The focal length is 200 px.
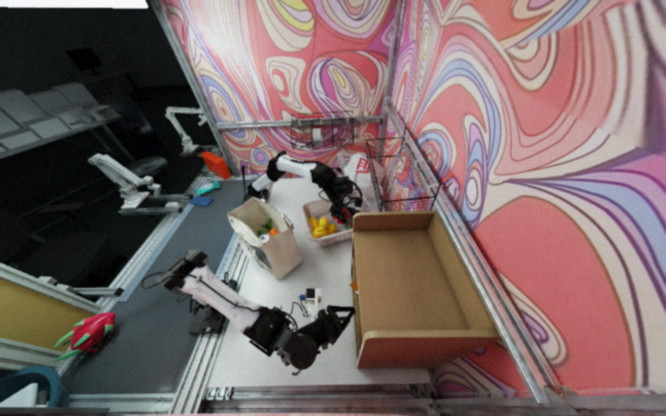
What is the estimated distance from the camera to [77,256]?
135.2cm

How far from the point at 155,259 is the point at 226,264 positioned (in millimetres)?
371

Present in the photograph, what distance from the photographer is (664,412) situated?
0.180 m

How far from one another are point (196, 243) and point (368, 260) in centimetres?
94.3

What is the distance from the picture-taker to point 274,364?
0.665 m

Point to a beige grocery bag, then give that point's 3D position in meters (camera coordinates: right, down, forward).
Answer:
[277, 251], at (-0.206, 0.164, 0.749)

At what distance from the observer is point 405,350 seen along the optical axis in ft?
1.463

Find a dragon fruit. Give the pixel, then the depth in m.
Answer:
(95, 323), 0.696 m

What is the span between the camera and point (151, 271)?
936 mm

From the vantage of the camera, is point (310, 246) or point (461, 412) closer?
point (461, 412)

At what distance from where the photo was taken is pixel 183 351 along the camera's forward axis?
706mm

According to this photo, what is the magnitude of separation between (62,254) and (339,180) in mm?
2004

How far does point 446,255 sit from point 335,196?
1.565 ft

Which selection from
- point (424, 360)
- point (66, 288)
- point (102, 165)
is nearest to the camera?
point (424, 360)

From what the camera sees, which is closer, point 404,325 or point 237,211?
point 404,325

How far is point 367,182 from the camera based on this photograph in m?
1.138

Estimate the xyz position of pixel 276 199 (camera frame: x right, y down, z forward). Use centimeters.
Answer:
(-35.6, -5.2, 125.1)

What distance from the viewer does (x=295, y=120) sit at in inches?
45.71

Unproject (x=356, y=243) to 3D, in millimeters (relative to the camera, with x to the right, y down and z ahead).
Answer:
(72, 109, 607)
